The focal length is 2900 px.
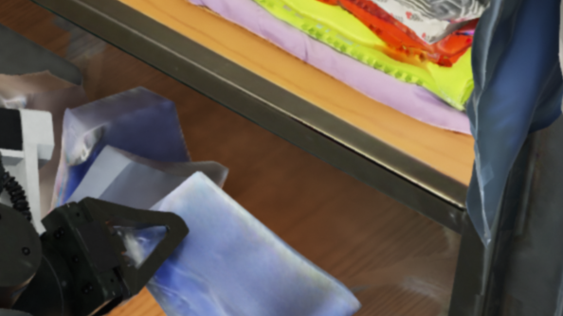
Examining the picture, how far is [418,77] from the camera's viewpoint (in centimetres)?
170.2

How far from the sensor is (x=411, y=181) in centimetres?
165.7

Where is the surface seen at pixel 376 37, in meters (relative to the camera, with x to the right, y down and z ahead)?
(0.056, -0.072, 1.719)

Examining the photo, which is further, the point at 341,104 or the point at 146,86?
the point at 146,86

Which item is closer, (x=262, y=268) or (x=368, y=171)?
(x=368, y=171)

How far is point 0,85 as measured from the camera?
194.0cm

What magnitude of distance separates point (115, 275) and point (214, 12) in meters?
0.173

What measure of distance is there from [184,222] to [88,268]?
0.103 m

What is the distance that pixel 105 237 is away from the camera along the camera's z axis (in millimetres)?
1747

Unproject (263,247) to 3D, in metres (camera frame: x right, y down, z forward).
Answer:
(-0.011, 0.057, 1.838)

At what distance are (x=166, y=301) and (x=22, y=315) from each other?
0.169 m

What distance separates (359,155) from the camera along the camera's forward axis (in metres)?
1.674

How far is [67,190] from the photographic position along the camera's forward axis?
6.444 feet

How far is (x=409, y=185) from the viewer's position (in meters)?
1.658

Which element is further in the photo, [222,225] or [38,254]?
[222,225]

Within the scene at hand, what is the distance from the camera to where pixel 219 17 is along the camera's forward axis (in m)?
1.772

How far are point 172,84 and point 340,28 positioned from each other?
504 millimetres
